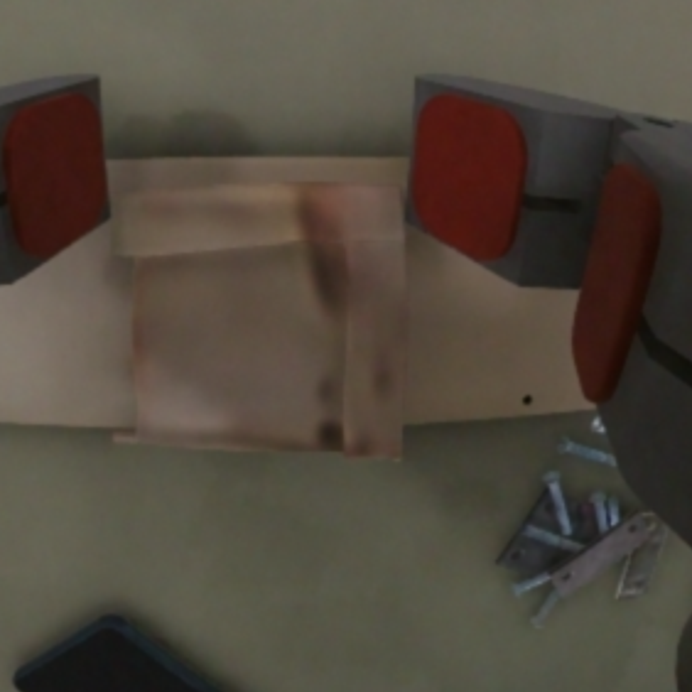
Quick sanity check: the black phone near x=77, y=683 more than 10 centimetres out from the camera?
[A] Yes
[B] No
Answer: [A] Yes
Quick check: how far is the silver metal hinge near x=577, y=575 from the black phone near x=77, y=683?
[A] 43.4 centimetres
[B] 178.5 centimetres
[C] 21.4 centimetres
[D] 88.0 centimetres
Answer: [C] 21.4 centimetres
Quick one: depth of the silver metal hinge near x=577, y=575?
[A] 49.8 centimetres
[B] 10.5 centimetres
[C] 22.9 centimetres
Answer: [C] 22.9 centimetres
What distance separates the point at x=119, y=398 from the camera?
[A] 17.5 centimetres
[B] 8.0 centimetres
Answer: [A] 17.5 centimetres
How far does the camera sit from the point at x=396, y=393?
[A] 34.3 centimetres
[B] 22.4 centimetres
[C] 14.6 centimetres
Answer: [C] 14.6 centimetres
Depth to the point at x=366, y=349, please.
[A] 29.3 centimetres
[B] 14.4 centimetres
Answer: [B] 14.4 centimetres
